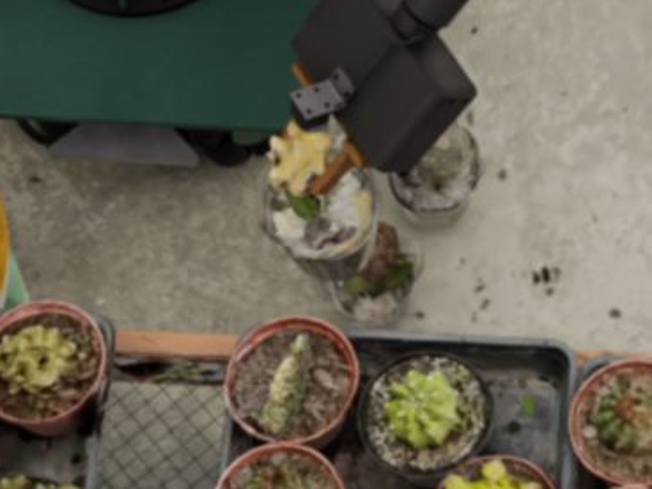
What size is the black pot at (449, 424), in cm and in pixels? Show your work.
Physical size ≈ 10.0 cm
Edges: (393, 472), (456, 356)
Size in the image = √((456 - 393)² + (472 - 356)²) = 132 px
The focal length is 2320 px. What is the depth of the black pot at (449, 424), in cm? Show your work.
Depth = focal length · physical size / size in the image = 2320 · 10.0 / 132 = 175.8 cm
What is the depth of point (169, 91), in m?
2.451
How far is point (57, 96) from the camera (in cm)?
245.2
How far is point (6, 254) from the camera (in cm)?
231.9
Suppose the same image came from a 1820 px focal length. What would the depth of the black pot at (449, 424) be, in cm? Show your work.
Depth = focal length · physical size / size in the image = 1820 · 10.0 / 132 = 137.9 cm
